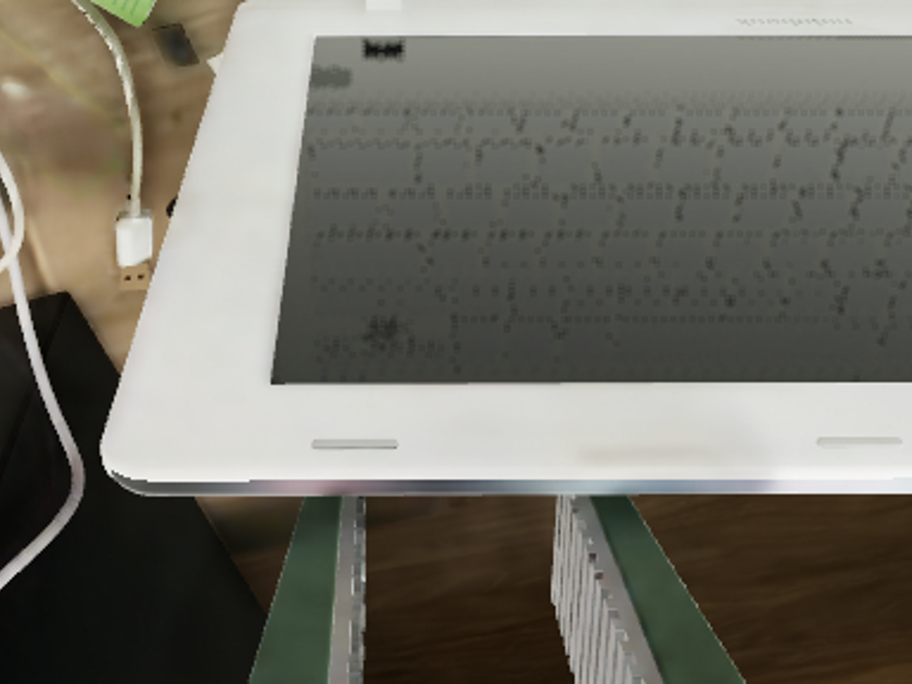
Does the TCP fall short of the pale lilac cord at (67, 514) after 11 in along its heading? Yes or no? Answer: no
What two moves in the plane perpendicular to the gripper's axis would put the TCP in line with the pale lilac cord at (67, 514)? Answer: left by 4.1 in and down by 2.6 in
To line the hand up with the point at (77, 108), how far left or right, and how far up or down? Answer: left by 4.4 in and up by 1.6 in
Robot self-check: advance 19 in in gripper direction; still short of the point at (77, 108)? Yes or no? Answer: no
